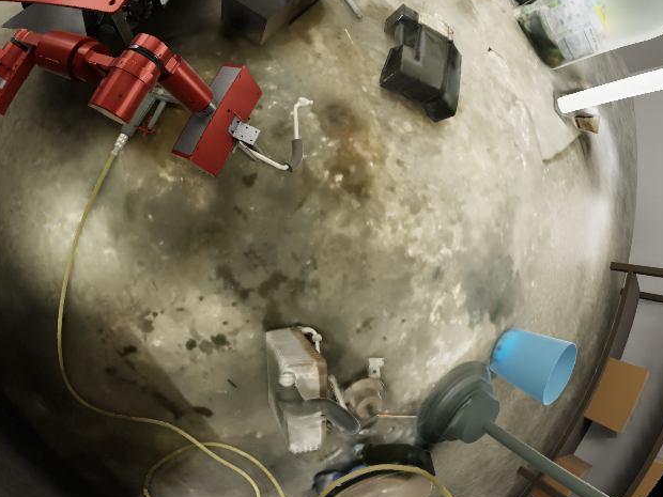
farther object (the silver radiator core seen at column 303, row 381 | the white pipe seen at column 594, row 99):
The white pipe.
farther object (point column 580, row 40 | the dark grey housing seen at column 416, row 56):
Point column 580, row 40.
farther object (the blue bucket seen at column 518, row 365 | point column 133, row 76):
The blue bucket seen at column 518, row 365.
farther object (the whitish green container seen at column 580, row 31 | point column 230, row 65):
The whitish green container seen at column 580, row 31.
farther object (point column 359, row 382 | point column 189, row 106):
Point column 359, row 382.
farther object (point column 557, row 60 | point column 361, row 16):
Point column 557, row 60.
